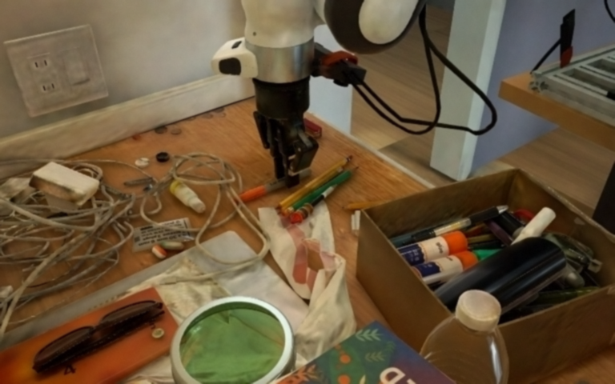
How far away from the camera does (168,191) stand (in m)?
0.80

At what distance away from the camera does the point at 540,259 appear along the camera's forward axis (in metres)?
0.52

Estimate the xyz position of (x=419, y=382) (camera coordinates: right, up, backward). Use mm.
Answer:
(64, -110, -305)

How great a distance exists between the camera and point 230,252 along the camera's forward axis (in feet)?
2.21

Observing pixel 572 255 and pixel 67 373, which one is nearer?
pixel 67 373

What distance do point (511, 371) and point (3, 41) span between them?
0.78m

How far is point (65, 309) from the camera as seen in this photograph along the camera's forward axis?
0.60m

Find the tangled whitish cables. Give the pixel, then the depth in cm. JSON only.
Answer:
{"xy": [6, 290], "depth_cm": 61.4}

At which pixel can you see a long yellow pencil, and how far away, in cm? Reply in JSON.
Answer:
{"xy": [286, 201], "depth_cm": 76.5}

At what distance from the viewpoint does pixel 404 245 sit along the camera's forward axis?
605 mm

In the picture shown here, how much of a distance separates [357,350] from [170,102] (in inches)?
28.80

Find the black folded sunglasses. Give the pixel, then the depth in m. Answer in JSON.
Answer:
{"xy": [38, 362], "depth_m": 0.491}

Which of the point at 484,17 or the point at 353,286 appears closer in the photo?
the point at 353,286

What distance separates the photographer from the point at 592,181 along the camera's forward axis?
2.08 m

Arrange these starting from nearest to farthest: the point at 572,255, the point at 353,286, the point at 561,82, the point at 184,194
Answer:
the point at 572,255
the point at 353,286
the point at 184,194
the point at 561,82

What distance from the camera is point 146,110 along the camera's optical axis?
929 millimetres

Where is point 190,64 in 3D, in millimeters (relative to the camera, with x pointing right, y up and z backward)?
(-211, 231, -956)

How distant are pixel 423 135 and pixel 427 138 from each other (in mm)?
26

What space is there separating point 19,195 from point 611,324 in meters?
0.77

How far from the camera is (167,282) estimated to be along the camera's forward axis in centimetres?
62.1
